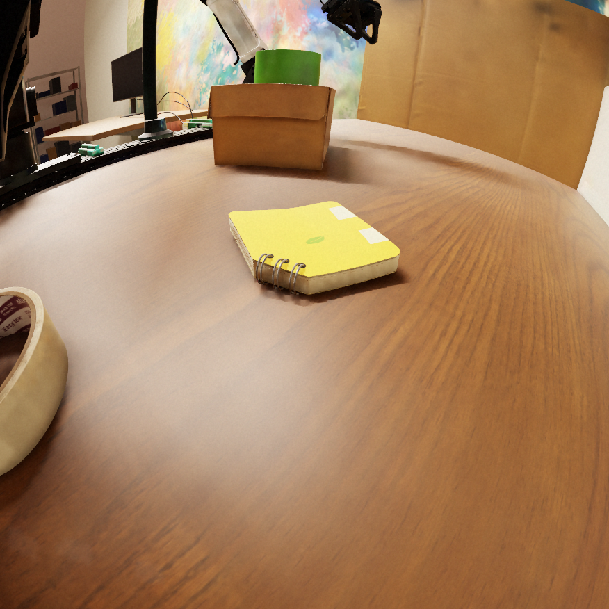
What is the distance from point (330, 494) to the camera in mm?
78

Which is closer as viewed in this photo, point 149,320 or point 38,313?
point 38,313

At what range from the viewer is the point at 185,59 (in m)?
1.33

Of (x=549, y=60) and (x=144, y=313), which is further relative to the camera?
(x=549, y=60)

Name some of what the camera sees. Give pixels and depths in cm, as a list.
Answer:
- beige tape roll (16, 409): 6.6 cm
- cardboard box (249, 117): 29.7 cm

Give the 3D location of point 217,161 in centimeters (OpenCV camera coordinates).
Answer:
(-10.6, -17.2, 33.3)

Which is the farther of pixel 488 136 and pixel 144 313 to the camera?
pixel 488 136

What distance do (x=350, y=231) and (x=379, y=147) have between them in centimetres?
42.0

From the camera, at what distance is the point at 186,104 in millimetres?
1519

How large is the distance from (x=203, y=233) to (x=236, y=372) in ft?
0.39

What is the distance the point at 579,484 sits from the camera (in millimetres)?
69

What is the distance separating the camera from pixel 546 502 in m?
0.07

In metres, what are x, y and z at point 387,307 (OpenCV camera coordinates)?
(0.040, 0.002, 0.145)

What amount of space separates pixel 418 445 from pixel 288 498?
0.05 metres

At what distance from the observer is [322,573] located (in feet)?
0.19

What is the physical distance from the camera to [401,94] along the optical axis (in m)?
0.84

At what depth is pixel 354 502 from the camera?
7.6cm

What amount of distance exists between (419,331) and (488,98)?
38.75 inches
